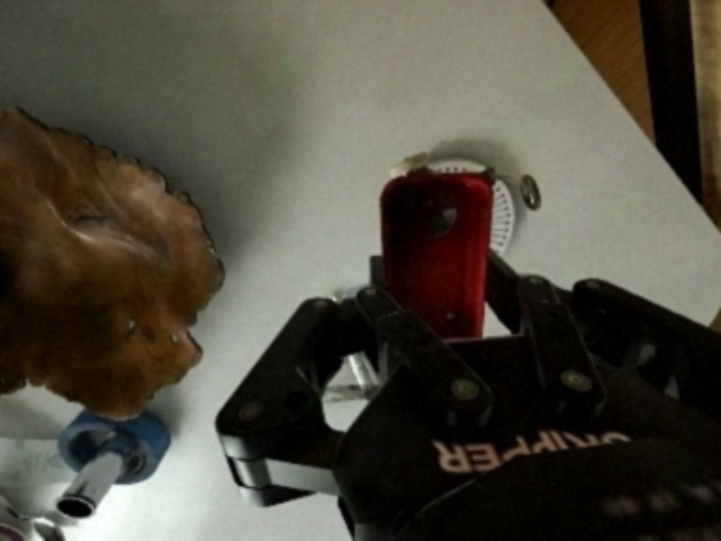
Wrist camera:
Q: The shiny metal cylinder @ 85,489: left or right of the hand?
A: left
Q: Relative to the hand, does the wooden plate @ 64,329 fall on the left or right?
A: left
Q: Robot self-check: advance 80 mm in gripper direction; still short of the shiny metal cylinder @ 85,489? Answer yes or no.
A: no
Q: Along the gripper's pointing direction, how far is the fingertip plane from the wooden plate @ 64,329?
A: 80 mm
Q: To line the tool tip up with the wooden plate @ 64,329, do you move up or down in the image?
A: down
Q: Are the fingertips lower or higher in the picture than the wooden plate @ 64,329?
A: higher
